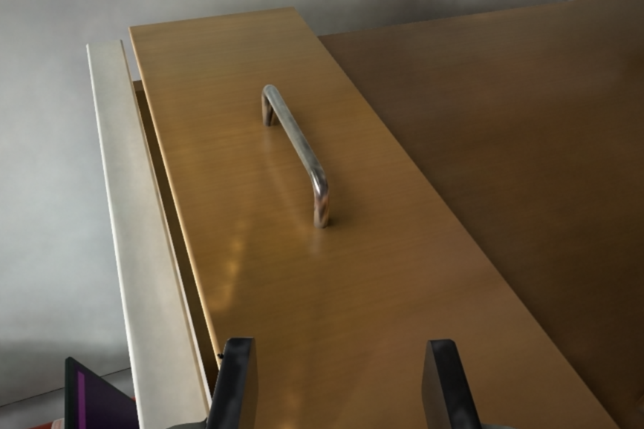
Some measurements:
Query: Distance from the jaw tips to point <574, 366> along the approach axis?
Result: 9.4 centimetres
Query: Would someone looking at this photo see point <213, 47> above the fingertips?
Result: yes
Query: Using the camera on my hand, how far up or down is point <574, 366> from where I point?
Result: 9.5 centimetres down
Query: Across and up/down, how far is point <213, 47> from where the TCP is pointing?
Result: 9.2 centimetres left, 1.6 centimetres up
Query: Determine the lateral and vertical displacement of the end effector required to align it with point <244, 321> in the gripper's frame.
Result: 4.1 centimetres left, 5.7 centimetres down
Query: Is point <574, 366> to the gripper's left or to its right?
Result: right
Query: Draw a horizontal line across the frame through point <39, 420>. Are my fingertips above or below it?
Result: above
